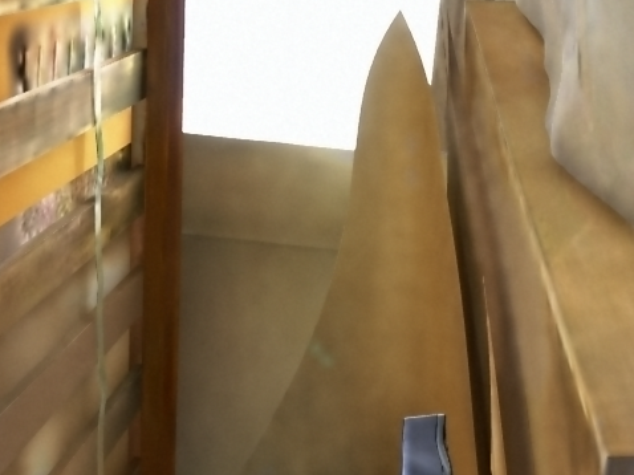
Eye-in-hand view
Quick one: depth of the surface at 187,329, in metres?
Close to 1.498 m.
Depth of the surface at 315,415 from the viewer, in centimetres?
Depth: 16.8 cm.
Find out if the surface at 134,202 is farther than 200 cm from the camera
nope
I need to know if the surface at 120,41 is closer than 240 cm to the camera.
yep
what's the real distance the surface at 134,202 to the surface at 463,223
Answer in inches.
About 43.7 in.
